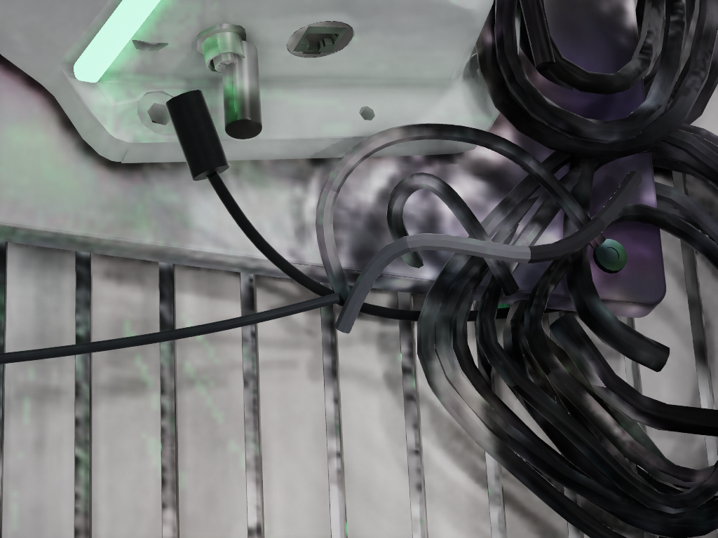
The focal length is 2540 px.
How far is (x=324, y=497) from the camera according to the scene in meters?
0.87

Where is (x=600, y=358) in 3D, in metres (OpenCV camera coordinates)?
(0.086, 0.032, 0.902)

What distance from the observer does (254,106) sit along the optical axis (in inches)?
33.61

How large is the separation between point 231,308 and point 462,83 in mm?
123

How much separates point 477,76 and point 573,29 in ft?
0.19

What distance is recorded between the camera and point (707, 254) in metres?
0.94

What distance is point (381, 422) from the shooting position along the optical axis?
89.4cm

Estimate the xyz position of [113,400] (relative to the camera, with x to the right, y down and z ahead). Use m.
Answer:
(-0.083, 0.044, 0.859)

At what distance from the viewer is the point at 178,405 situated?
86.8 centimetres

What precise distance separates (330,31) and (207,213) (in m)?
0.08

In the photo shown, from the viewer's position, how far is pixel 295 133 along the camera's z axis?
0.90 meters

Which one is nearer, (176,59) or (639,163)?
(176,59)

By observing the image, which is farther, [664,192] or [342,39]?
[664,192]

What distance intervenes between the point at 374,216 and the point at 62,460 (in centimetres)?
14.9

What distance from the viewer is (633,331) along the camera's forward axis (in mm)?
913

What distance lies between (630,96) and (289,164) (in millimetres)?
147

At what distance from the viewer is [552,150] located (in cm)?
94.8

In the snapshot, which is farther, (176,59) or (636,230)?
(636,230)

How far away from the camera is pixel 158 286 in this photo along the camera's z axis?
0.89 meters

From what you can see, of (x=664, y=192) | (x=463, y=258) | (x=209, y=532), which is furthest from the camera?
(x=664, y=192)

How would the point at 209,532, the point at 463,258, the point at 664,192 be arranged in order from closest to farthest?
1. the point at 209,532
2. the point at 463,258
3. the point at 664,192

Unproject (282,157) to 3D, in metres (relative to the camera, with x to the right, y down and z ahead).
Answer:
(-0.027, -0.039, 0.903)

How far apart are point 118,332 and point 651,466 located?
0.19 meters
